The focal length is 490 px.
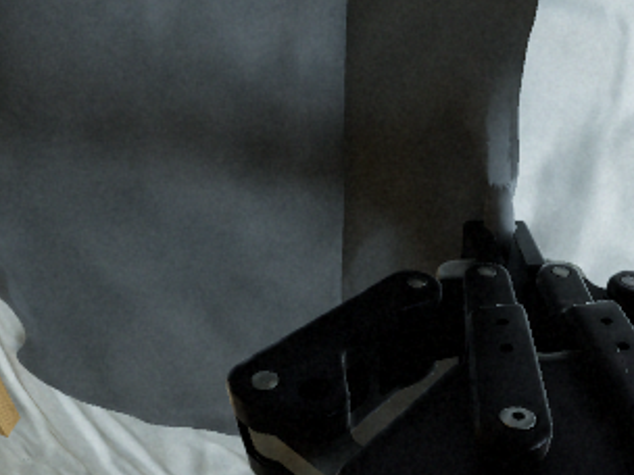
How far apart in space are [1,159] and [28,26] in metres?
0.08

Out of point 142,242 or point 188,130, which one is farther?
point 142,242

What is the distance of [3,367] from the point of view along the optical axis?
343mm

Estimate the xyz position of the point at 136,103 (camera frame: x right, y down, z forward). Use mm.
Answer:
(-83, -59, 206)

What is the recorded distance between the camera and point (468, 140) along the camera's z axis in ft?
0.52

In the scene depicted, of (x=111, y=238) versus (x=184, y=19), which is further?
(x=111, y=238)

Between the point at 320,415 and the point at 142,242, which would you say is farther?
the point at 142,242

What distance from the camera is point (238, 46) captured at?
0.18 m

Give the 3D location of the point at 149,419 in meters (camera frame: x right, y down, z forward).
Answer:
(-0.123, 0.128, 0.321)

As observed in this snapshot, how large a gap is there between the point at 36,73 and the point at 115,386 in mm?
206

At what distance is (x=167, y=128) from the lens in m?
0.21

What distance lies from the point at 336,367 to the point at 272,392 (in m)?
0.01

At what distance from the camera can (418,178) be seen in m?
0.18

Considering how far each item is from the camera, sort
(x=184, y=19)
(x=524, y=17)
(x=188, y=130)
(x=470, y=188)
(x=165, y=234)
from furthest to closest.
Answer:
(x=165, y=234) > (x=188, y=130) > (x=184, y=19) > (x=470, y=188) > (x=524, y=17)

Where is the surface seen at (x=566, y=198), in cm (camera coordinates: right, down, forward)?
(11.4, -1.8, 20.4)

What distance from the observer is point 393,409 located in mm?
257

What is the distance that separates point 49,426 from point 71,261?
0.22 metres

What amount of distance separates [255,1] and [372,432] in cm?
23.9

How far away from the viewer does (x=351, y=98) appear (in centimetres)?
18.7

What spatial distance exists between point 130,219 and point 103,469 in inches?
11.23

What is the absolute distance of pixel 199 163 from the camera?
21.6 centimetres

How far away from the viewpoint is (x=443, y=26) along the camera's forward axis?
151mm

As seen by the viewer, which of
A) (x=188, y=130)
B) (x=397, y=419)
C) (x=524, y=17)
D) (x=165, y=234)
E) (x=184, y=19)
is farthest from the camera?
(x=165, y=234)
